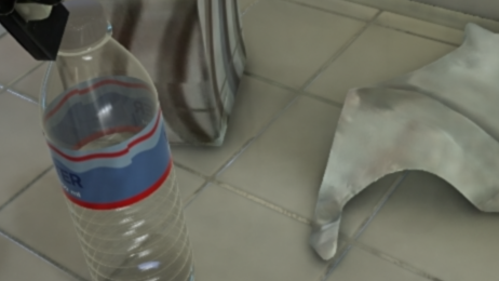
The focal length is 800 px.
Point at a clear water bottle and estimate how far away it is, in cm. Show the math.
Location: (131, 223)
Edges: (63, 193), (171, 157)
Size in the image = √((171 − 63)² + (193 − 157)²) = 114 px
Real size ≈ 5.8 cm
Distance from the camera = focal length × real size ÷ size in the image = 800 × 5.8 ÷ 114 = 40.7 cm
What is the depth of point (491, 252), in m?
0.47
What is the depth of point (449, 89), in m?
0.57
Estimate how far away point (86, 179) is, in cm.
39.6
